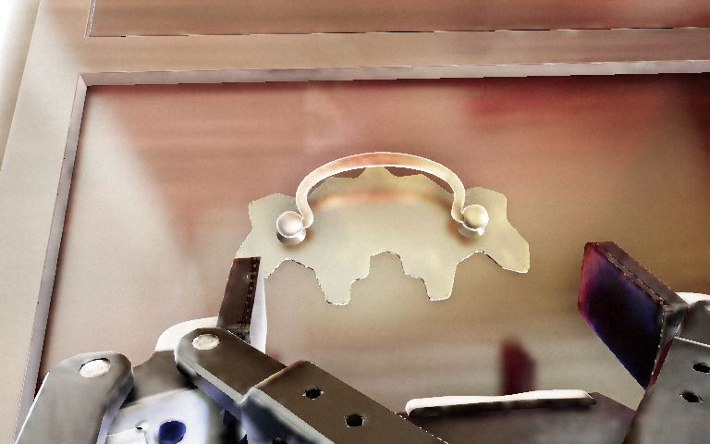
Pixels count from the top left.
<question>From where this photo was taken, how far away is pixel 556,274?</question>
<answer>0.204 m</answer>
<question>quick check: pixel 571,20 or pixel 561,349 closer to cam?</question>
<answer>pixel 561,349</answer>
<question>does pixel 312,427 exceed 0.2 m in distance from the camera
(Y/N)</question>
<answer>N</answer>
